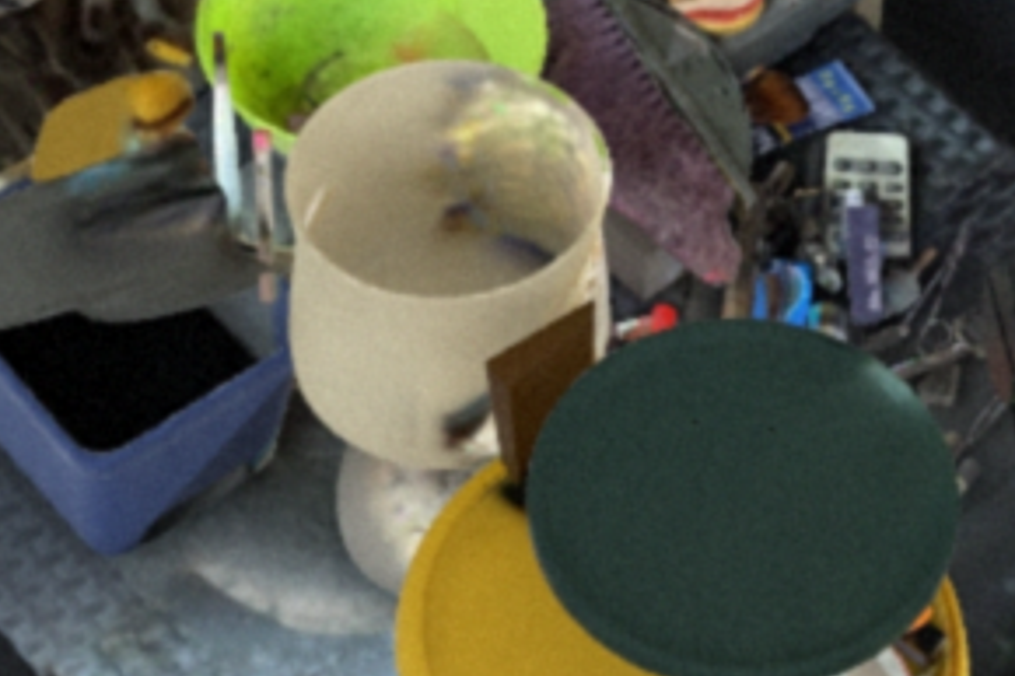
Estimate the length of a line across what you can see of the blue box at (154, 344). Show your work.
Actual span: about 21.4 cm
Opposite edges: (45, 117), (226, 493)
Span in the image = sqrt((226 - 45)^2 + (493 - 117)^2) = 417 px
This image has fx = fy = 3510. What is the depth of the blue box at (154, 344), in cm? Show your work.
Depth = focal length * actual span / span in the image = 3510 * 21.4 / 417 = 180.1 cm
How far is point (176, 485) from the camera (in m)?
1.707
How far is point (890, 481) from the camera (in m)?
1.457
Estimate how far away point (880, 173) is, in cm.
190.5
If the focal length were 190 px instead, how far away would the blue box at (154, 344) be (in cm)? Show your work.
Depth = focal length * actual span / span in the image = 190 * 21.4 / 417 = 9.8 cm
